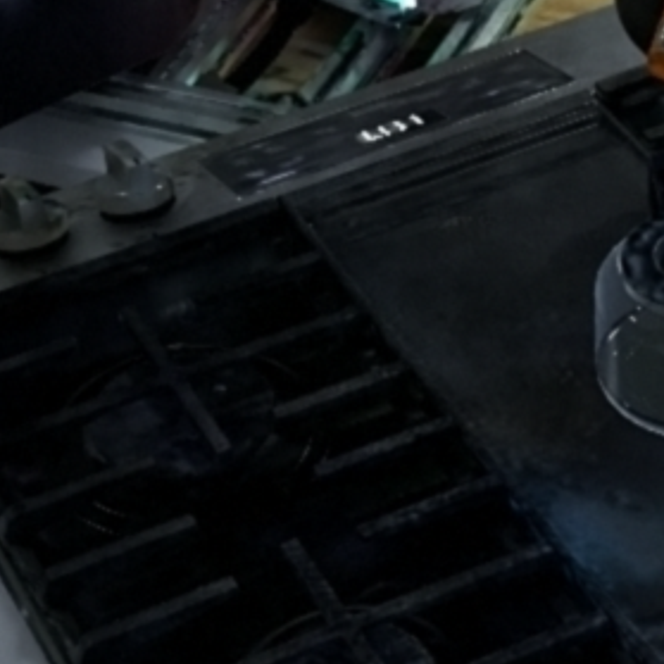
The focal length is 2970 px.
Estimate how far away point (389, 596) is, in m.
1.682
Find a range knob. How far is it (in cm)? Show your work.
Pixel: (24, 227)
Opposite edges: (27, 180), (27, 249)
Size in pixels = 249 - 180 = 69 px
Actual size ~ 4.5 cm
Distance = focal length * actual size / size in pixels = 2970 * 4.5 / 69 = 193.7 cm
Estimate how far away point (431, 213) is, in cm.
188.5
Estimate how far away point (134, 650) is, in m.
1.656
